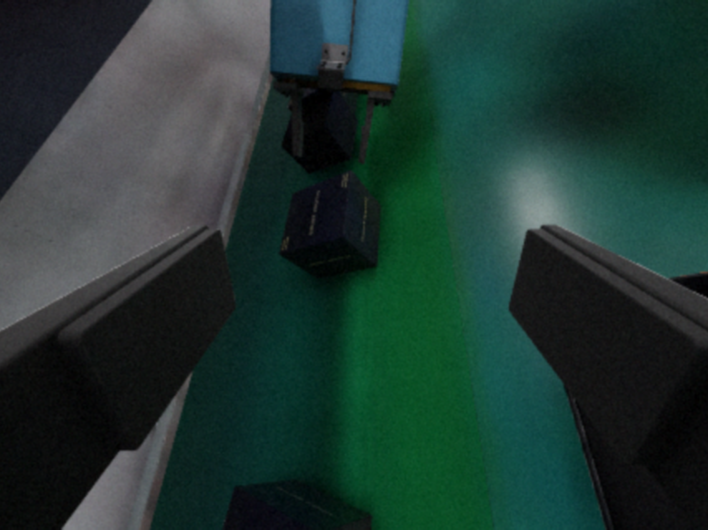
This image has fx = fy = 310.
Pixel (421, 390) vs pixel (105, 88), which is nearer the lens? pixel (421, 390)
I'd like the distance from the camera to the dark navy box located at (319, 244). I need it in meters. Digits only. 0.330
Pixel (105, 88) is how far from the dark navy box located at (319, 244) in meters? Digits only. 0.476
Tell me the distance from the viewpoint to pixel (521, 373). I need it in meters. Digits only. 0.243
Find the distance between pixel (420, 166) and the camera. I need it in meters. Digits only. 0.400
